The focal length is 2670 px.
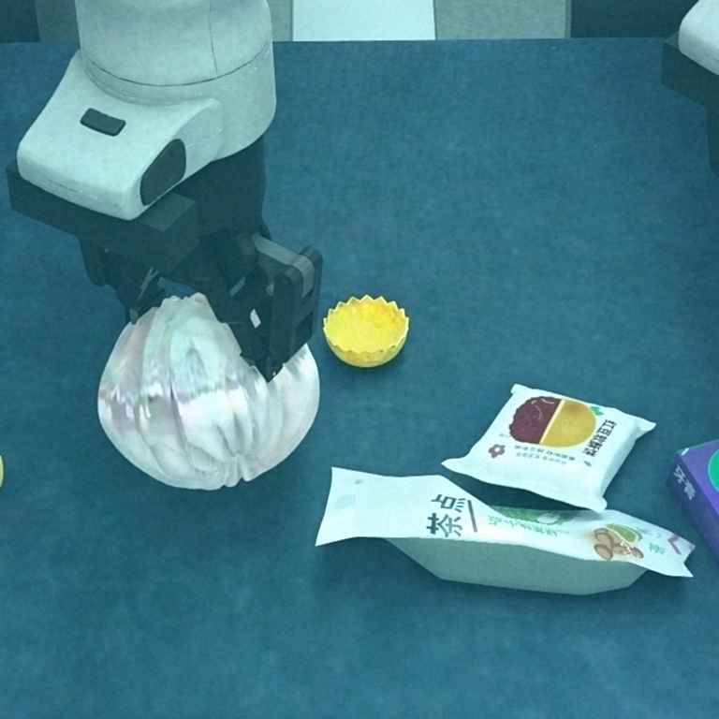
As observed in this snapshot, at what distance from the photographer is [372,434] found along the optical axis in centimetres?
145.7

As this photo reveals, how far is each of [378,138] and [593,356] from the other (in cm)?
23.8

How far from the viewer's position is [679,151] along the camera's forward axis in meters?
1.635

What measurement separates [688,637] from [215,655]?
0.781 feet

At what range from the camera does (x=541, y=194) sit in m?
1.607

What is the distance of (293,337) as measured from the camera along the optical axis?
1.294 meters

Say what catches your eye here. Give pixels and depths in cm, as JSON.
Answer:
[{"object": "small white snack bag", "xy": [575, 472], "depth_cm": 138.3}, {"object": "white ruffled ball", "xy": [205, 427], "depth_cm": 131.6}, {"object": "yellow scalloped cup", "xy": [355, 337], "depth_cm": 151.0}, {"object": "large white snack bag", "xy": [517, 535], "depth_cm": 132.2}]

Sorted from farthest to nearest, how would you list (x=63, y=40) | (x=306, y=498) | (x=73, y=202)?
1. (x=63, y=40)
2. (x=306, y=498)
3. (x=73, y=202)

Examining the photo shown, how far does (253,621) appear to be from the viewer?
4.455 ft

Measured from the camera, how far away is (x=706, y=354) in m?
1.497

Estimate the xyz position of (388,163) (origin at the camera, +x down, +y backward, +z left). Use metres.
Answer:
(-0.120, -1.634, -0.018)

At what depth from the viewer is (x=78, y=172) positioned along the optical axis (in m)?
1.187

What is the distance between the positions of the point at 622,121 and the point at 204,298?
0.407 metres

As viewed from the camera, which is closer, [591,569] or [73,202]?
[73,202]

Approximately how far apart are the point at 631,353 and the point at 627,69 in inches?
10.62

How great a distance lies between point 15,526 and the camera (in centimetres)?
141.3

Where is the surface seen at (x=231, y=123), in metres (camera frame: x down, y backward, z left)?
(-0.108, -1.216, 0.058)

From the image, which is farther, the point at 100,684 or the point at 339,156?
the point at 339,156
